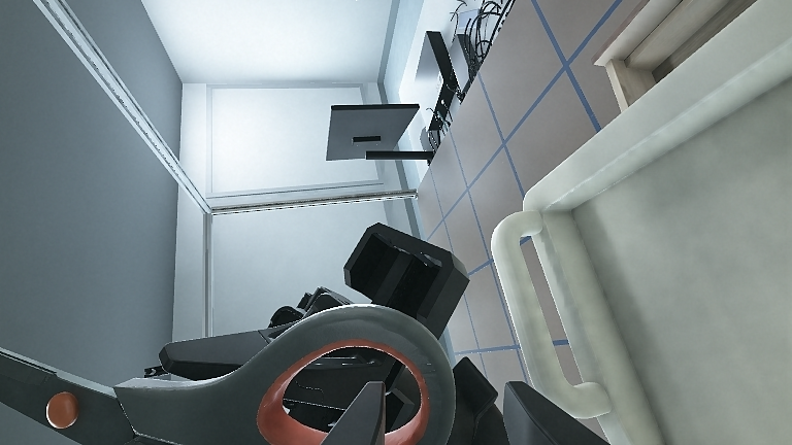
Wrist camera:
Which way is pixel [41, 421] from the gripper, left or right? Return JSON. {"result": "left"}
Work out how far left or right pixel [726, 388] is from the claw. Report lengths in cm. Return JSON. Positive means left. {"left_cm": -17}
How far is pixel [383, 357] from where the fingertips are in cm? Return JSON. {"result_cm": 6}
what's the forward distance to pixel [726, 388] from the fingertips along the gripper's axis
Report lengths in cm. Return JSON. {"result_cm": 9}
